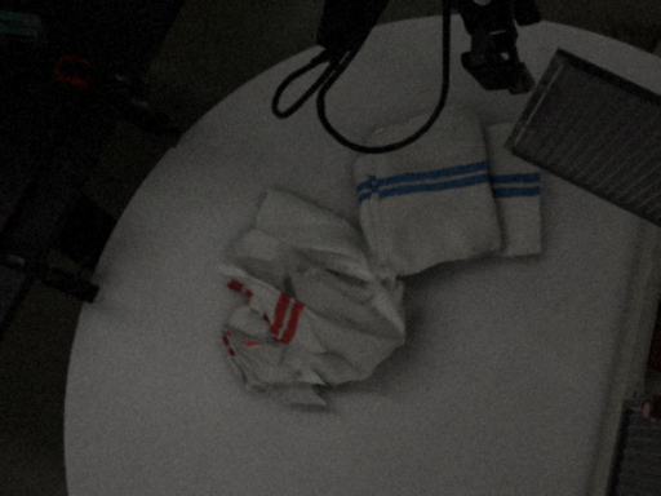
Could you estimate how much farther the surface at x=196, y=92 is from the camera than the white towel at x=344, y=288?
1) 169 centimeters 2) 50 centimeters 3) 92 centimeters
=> 3) 92 centimeters
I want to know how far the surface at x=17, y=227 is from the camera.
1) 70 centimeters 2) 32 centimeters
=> 1) 70 centimeters
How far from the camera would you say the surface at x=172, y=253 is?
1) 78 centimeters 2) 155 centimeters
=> 1) 78 centimeters
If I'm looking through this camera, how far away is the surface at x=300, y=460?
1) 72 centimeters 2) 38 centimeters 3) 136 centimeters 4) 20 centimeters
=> 1) 72 centimeters
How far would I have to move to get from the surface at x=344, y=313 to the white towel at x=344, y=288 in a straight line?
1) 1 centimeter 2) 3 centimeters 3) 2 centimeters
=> 2) 3 centimeters
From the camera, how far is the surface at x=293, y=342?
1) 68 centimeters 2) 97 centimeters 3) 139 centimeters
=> 1) 68 centimeters
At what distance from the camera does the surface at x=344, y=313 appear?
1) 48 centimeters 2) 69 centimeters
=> 2) 69 centimeters
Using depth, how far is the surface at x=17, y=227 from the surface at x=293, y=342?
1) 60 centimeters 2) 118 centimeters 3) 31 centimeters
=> 3) 31 centimeters
